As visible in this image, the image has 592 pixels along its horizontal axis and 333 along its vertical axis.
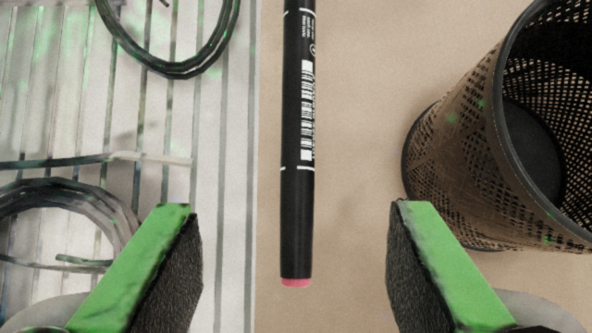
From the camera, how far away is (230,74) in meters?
0.36

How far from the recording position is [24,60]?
36.6 centimetres

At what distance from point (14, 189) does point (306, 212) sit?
0.31m

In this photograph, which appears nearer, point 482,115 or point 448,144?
point 482,115

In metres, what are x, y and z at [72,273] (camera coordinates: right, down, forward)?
(-0.189, 0.091, 0.331)

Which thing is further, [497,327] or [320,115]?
[320,115]

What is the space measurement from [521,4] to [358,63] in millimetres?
97

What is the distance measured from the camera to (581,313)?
18.7 centimetres

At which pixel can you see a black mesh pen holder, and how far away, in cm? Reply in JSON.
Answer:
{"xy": [494, 195], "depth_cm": 12.0}

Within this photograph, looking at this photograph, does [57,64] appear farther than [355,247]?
Yes

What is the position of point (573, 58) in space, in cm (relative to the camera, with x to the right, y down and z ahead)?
(11.0, -4.3, 15.5)

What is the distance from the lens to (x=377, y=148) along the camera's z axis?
20.2 cm

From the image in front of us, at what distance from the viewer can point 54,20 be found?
1.225ft

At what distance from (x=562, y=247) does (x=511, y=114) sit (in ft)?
0.34

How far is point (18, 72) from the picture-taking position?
364mm

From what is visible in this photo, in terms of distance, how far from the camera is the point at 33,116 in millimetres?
357

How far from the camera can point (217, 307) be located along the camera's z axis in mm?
327

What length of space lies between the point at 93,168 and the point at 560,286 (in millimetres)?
350
